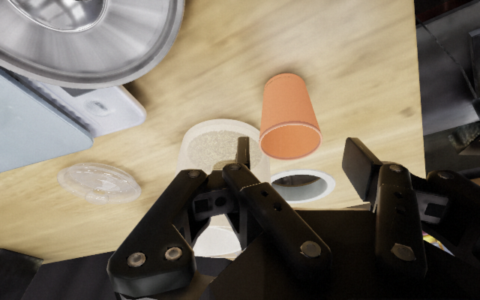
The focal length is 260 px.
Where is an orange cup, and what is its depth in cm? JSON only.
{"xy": [281, 134], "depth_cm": 19.6}
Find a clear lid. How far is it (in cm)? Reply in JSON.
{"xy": [88, 181], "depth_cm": 29.6}
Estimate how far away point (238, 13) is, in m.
0.153
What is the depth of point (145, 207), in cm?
39.7
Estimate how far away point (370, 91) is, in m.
0.202
